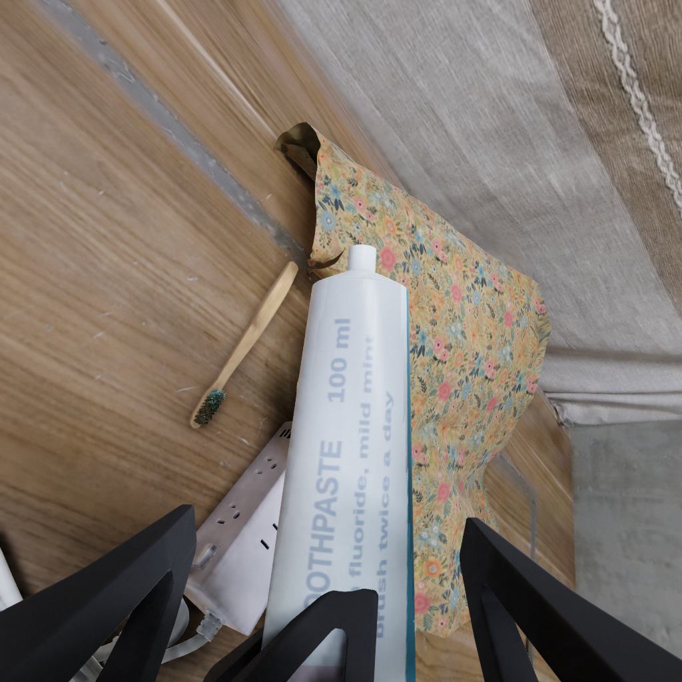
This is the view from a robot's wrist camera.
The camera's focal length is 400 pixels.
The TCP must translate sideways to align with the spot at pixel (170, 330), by 12.5 centimetres to the left.
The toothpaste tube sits 3.4 centimetres from the gripper's fingertips.
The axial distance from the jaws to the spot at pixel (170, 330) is 20.2 centimetres.
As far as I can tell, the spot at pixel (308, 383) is 14.2 centimetres from the camera.
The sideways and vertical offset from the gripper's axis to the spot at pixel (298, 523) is 1.2 centimetres to the left and 2.5 centimetres down.
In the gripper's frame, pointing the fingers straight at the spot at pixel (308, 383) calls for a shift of 0.9 centimetres to the left and 2.0 centimetres up.
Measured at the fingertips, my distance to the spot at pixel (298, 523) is 4.0 centimetres.
